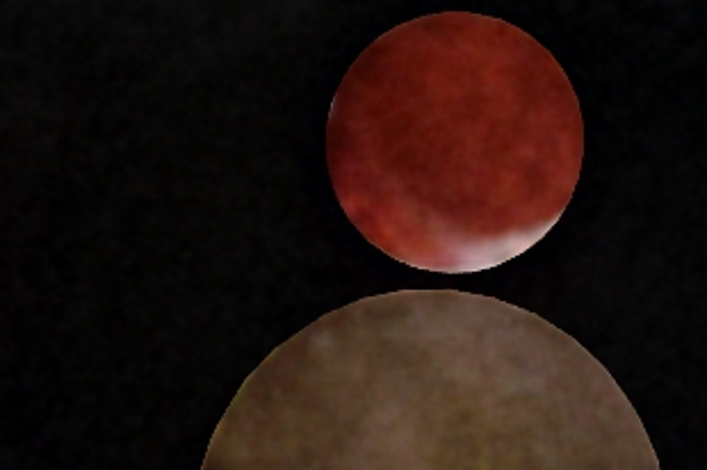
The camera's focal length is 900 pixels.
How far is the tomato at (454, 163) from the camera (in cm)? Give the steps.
Real size ≈ 4.7 cm
Endpoints: (454, 11), (454, 273)
Apparent size = 273 - 11 = 262 px
Depth = focal length * real size / apparent size = 900 * 4.7 / 262 = 16.1 cm
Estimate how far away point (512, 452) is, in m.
0.086
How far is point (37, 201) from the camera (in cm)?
18.0
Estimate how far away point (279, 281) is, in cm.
18.8
